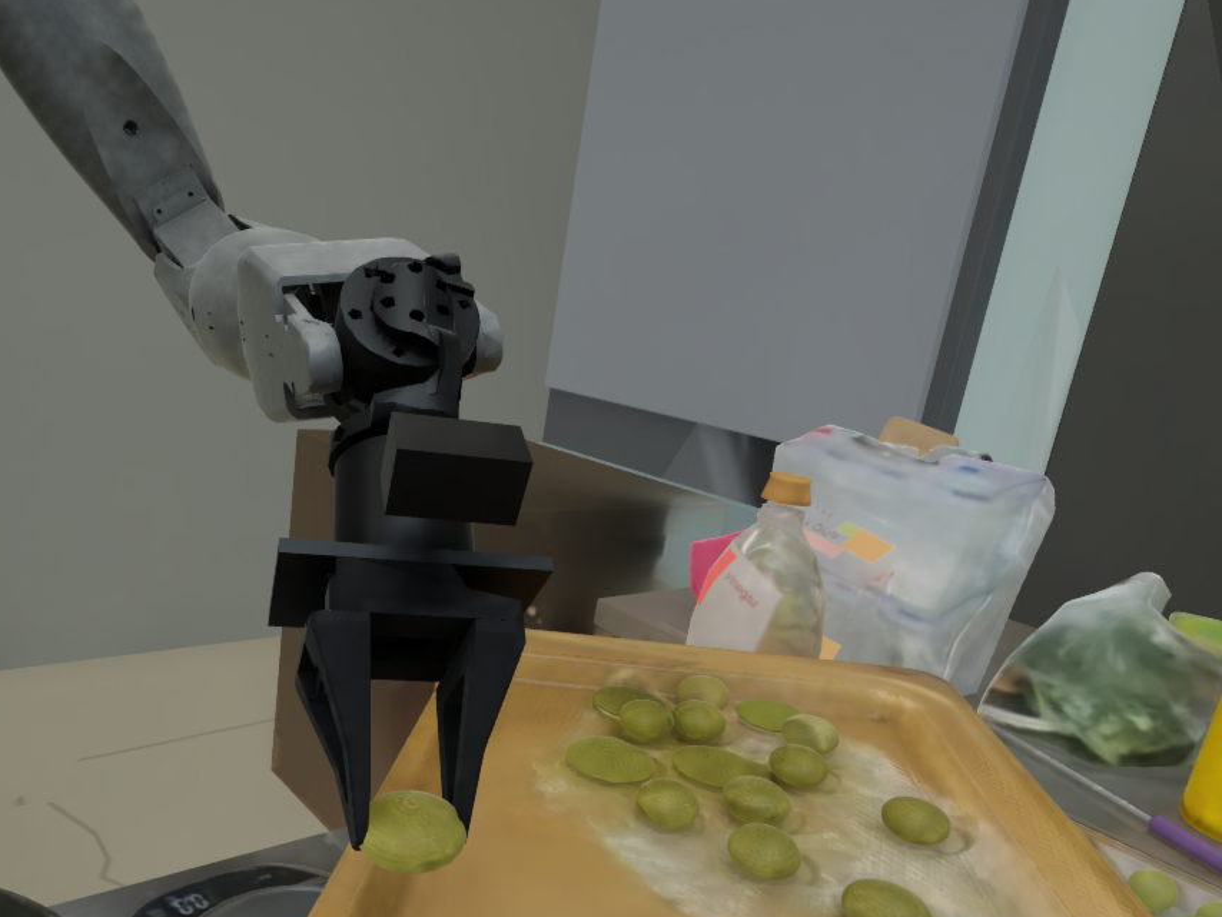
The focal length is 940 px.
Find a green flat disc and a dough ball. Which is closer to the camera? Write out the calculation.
Green flat disc: at (627, 766), depth: about 54.7 cm
Dough ball: at (422, 823), depth: about 31.7 cm
Compare the depths: 31.7 < 54.7
Answer: dough ball
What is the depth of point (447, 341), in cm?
38.2
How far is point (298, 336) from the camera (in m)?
0.41
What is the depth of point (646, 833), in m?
0.49
